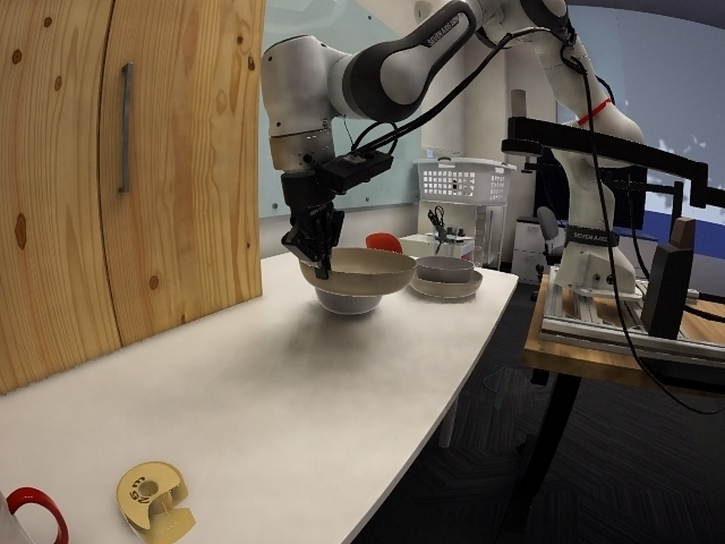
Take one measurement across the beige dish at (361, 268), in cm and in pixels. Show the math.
Actual span ≈ 19.2 cm
Edge pixels: (301, 272), (415, 272)
Span in the image = 415 - 301 = 114 px
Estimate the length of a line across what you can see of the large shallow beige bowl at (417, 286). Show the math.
Actual span ≈ 18.1 cm
Edge pixels: (413, 287), (481, 282)
Span in the image = √((481 - 413)² + (287 - 282)²) = 68 px
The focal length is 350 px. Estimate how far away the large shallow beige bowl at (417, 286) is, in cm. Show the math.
Depth = focal length · actual span / span in the image = 350 · 18.1 / 68 = 93.2 cm
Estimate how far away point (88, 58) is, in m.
0.387
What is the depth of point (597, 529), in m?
0.754
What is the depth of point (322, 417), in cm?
42.5
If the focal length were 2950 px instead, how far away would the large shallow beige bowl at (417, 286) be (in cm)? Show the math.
Depth = focal length · actual span / span in the image = 2950 · 18.1 / 68 = 785.2 cm
